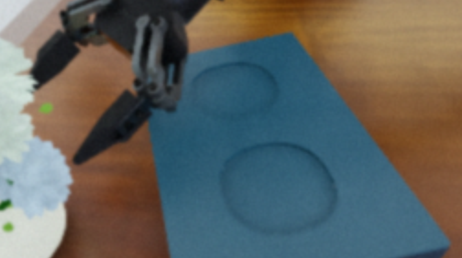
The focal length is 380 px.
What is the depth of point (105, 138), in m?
0.246
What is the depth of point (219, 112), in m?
0.299
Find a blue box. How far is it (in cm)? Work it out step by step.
Pixel: (266, 191)
Edge pixels: (161, 203), (384, 153)
Apparent span = sqrt((384 - 161)**2 + (203 - 153)**2) = 229 px
True span ~ 14.8 cm
Distance = focal length * true span / apparent span = 380 * 14.8 / 229 = 24.6 cm
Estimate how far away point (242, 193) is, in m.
0.244
